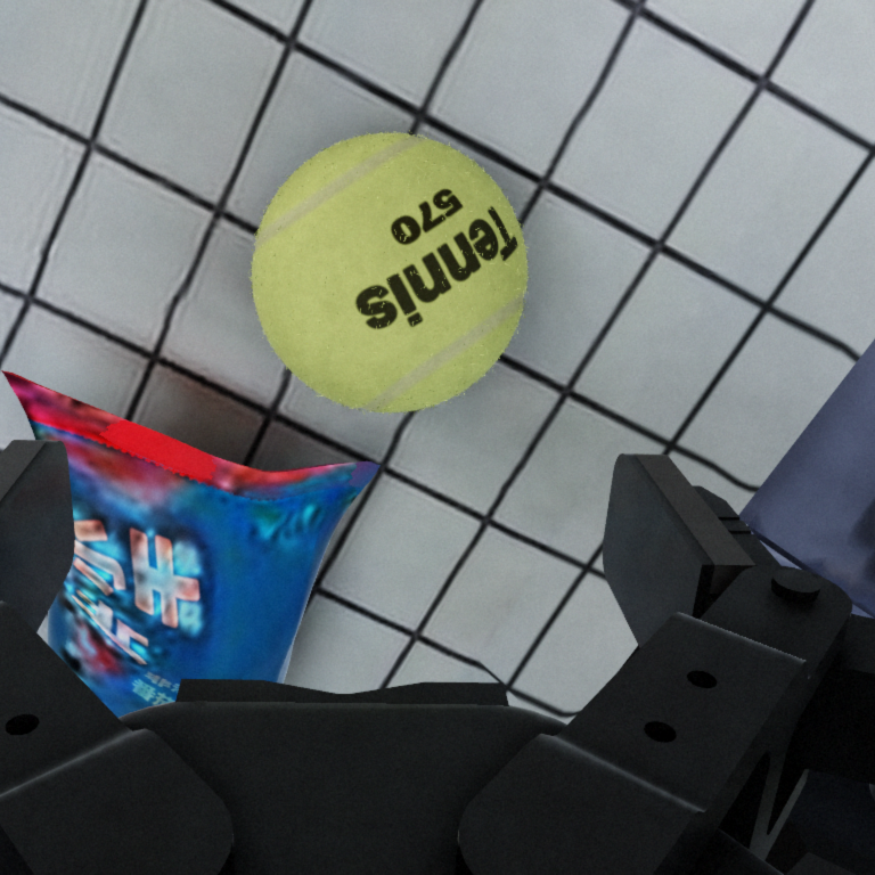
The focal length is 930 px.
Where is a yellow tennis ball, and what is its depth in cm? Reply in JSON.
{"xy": [430, 272], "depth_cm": 19.9}
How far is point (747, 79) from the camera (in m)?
0.246
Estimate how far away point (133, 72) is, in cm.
24.4
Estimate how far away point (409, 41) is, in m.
0.241
